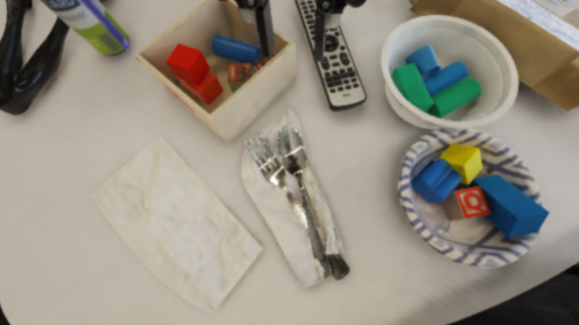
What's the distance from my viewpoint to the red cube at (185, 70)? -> Roughly 0.265 m from the viewpoint.
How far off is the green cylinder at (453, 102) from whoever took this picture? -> I'd estimate 0.258 m.
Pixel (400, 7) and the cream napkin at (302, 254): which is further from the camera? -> Pixel (400, 7), by depth.
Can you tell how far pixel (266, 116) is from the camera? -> That's 0.308 m.
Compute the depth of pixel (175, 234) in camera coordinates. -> Around 0.260 m.
